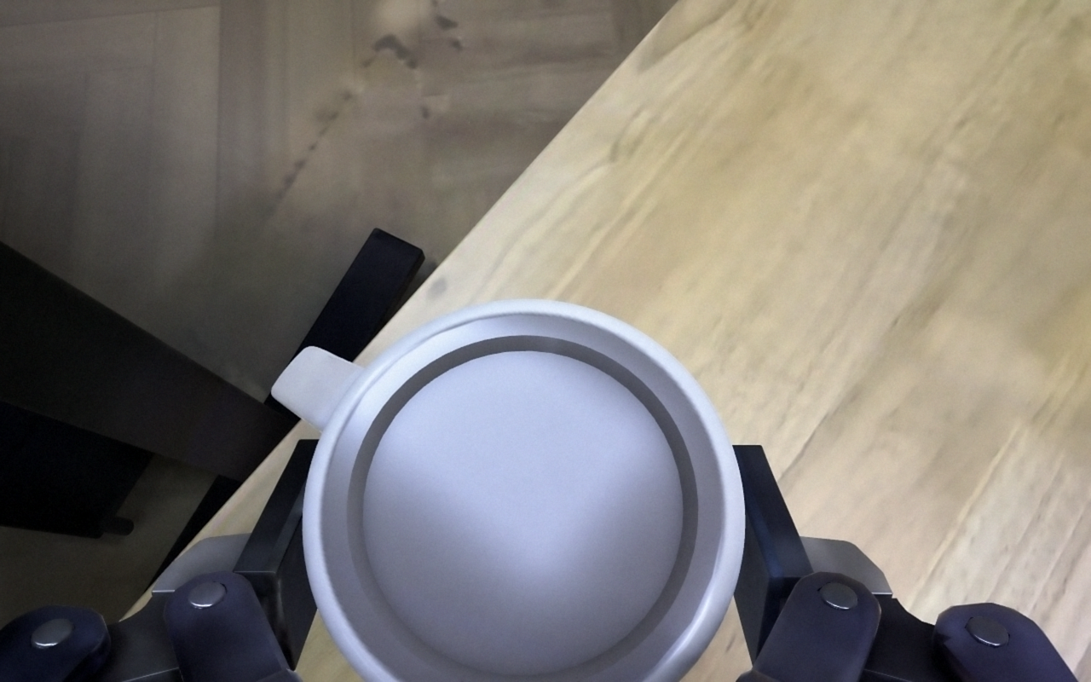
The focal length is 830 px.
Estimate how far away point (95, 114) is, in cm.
111.4
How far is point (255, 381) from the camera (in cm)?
99.2
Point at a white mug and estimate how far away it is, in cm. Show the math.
Position in the image: (584, 563)
Edge pixels: (305, 490), (743, 490)
Span in pixels = 743 − 305 = 438 px
Actual span ≈ 6.7 cm
Depth = focal length × actual span ÷ span in pixels = 830 × 6.7 ÷ 438 = 12.7 cm
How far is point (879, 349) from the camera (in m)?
0.283
